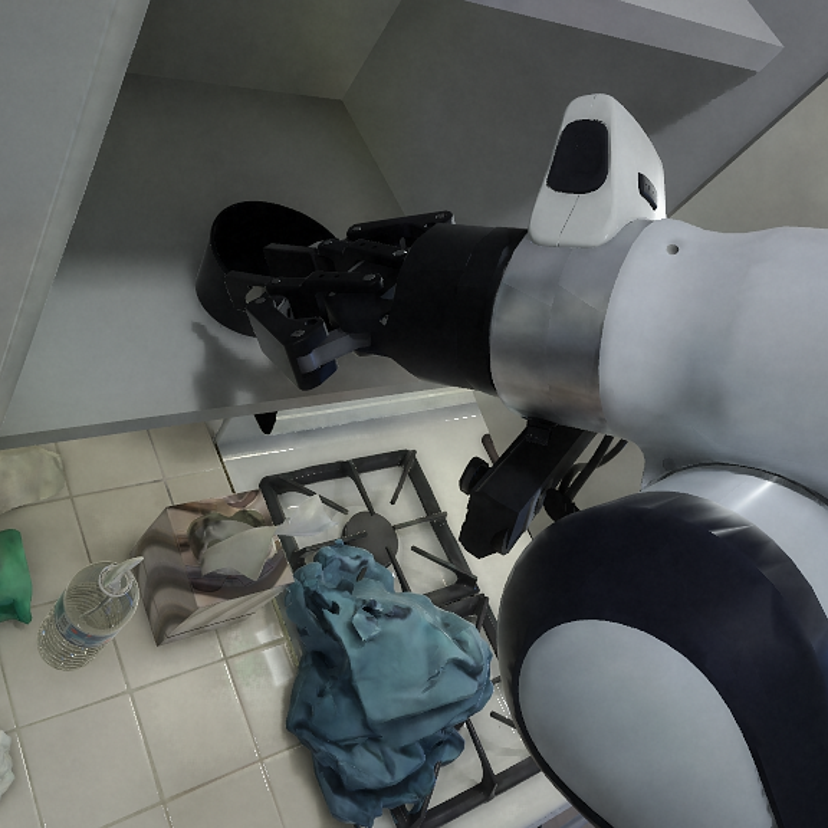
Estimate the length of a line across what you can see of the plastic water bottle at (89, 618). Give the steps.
Real span ≈ 6.2 cm
Edges: (61, 593), (113, 638)
Apparent span = √((113 − 61)² + (638 − 593)²) = 69 px
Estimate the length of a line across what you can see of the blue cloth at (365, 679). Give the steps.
Real span ≈ 23.9 cm
Edges: (311, 758), (425, 595)
Apparent span = √((425 − 311)² + (758 − 595)²) = 199 px
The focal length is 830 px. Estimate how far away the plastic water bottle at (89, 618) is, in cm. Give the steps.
Distance from the camera = focal length × real span ÷ apparent span = 830 × 6.2 ÷ 69 = 74.6 cm
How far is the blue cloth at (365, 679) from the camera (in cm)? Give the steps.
Distance from the camera = focal length × real span ÷ apparent span = 830 × 23.9 ÷ 199 = 99.7 cm
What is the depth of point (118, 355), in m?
0.483
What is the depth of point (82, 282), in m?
0.496
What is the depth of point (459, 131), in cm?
62.3
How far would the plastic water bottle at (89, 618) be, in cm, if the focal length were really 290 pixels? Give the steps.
Distance from the camera = focal length × real span ÷ apparent span = 290 × 6.2 ÷ 69 = 26.1 cm
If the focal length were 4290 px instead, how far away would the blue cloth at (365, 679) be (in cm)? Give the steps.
Distance from the camera = focal length × real span ÷ apparent span = 4290 × 23.9 ÷ 199 = 515.2 cm
